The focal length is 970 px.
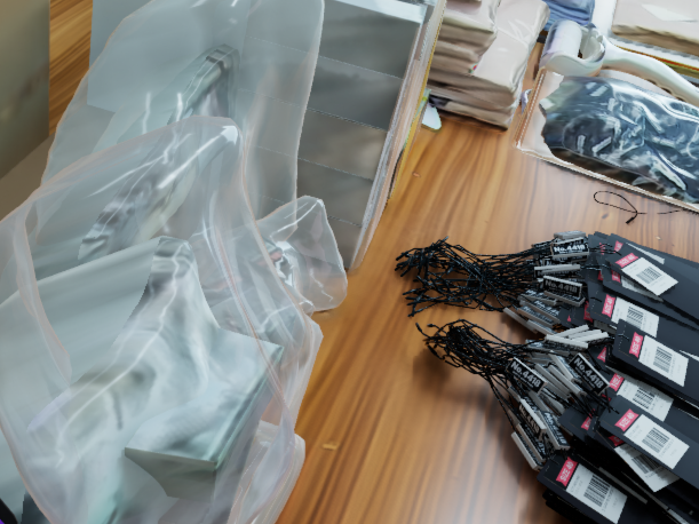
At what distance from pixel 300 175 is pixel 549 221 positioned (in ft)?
0.890

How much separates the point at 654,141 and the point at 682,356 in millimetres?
329

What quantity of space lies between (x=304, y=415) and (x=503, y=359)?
5.70 inches

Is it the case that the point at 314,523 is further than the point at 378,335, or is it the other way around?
the point at 378,335

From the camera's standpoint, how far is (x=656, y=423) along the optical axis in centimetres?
64.2

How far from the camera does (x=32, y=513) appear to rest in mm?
405

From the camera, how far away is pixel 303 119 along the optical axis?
0.715 meters

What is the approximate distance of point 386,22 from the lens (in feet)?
2.156

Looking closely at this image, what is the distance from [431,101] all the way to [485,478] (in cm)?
49.4

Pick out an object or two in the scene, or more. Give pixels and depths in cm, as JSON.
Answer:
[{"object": "black tag", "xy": [676, 283], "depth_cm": 78.0}]

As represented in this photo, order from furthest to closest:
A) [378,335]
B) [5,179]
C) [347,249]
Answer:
[347,249]
[378,335]
[5,179]

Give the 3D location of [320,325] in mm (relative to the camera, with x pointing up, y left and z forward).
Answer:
(-47, 21, 719)

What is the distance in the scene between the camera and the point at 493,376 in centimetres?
71.0

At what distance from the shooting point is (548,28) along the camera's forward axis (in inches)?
47.80

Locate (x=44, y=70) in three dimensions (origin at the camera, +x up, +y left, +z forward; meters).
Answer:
(0.146, 0.233, 0.729)

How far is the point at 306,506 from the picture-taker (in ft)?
1.918

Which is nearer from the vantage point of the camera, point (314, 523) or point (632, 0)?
point (314, 523)

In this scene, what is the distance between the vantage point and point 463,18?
0.964 metres
